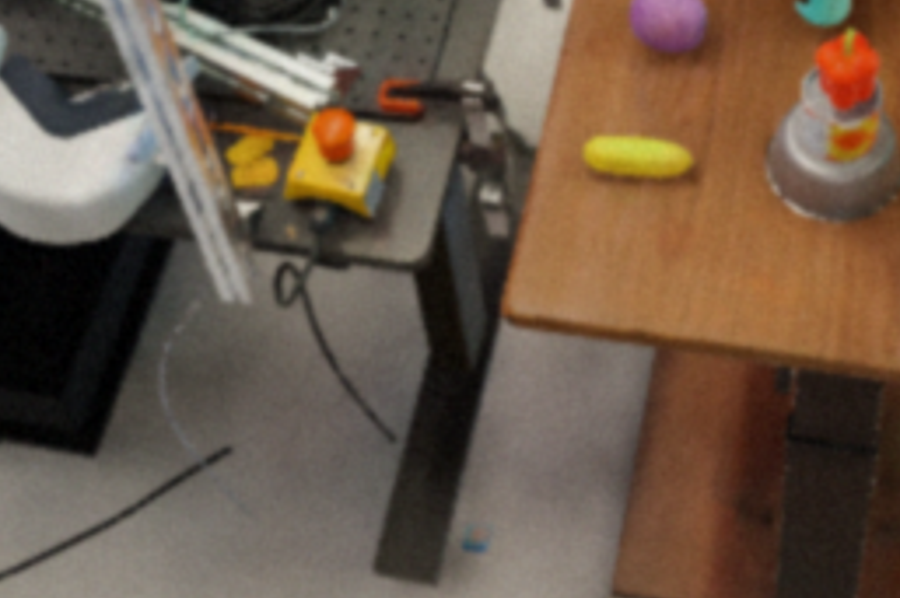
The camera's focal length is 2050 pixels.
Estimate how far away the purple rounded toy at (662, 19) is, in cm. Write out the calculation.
Real size ≈ 6.7 cm
Endpoints: (630, 19), (706, 19)
Size in the image = 706 − 630 = 76 px
Distance = focal length × real size / size in the image = 2050 × 6.7 / 76 = 180.7 cm
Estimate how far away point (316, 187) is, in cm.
173.8
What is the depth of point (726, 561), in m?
2.276
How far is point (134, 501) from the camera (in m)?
2.452
